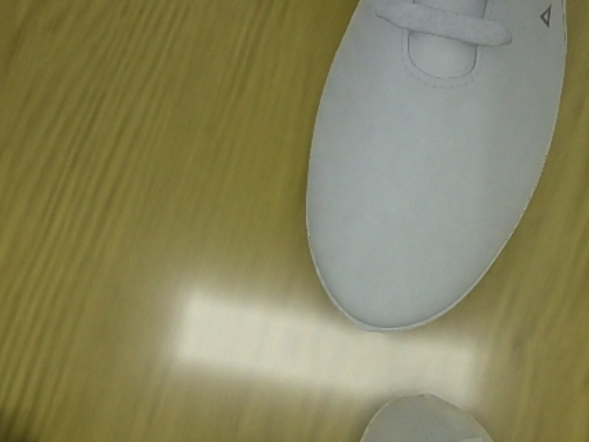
distance from camera to the white shoe near (430, 131)	288 mm.
range to the point at (401, 223)	293 mm.
range to the point at (335, 177)	302 mm.
